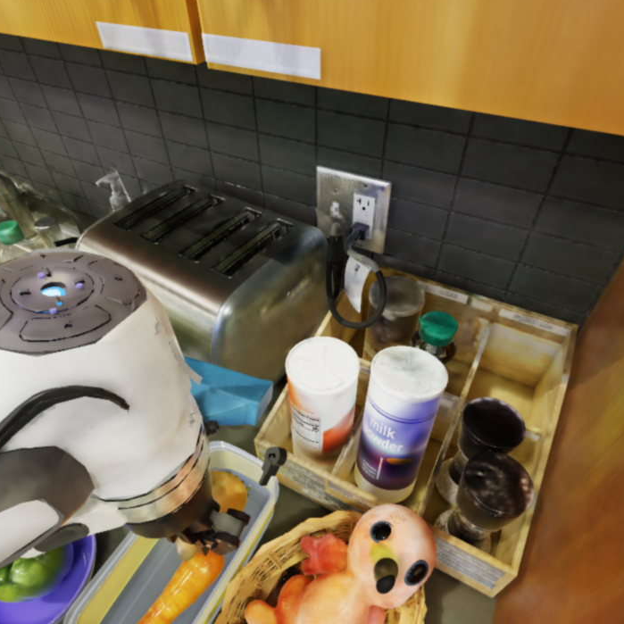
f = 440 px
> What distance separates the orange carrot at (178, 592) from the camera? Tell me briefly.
43.4 centimetres from the camera.
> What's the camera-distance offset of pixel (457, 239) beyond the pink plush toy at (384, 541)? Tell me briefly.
Just about 22.3 centimetres.
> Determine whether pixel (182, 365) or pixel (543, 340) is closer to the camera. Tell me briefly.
Pixel (182, 365).
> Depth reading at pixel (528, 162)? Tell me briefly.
49.1 centimetres.
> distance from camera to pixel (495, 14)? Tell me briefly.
Depth: 17.8 centimetres.
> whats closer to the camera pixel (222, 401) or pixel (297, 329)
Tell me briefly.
Going with pixel (222, 401).
